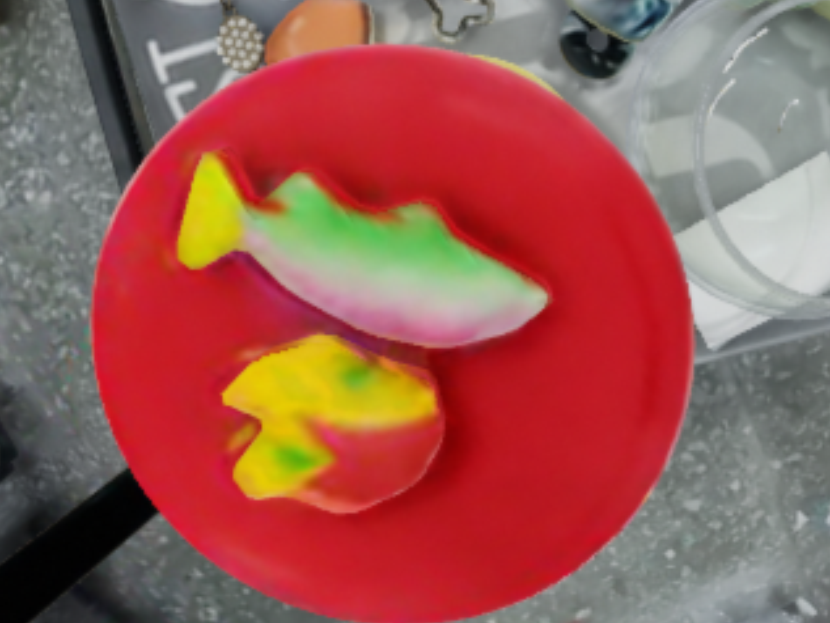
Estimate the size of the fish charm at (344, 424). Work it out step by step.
Physical size ≈ 2.5 cm
Edge pixels: (262, 424), (445, 424)
Size in pixels = 445 - 262 = 183 px
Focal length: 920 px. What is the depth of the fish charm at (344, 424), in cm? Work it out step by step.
Depth = focal length · physical size / size in pixels = 920 · 2.5 / 183 = 12.6 cm
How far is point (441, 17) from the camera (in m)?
0.267
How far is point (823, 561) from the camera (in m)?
0.623
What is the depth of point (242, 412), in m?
0.130
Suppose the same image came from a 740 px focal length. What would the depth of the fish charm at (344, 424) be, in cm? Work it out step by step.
Depth = focal length · physical size / size in pixels = 740 · 2.5 / 183 = 10.1 cm
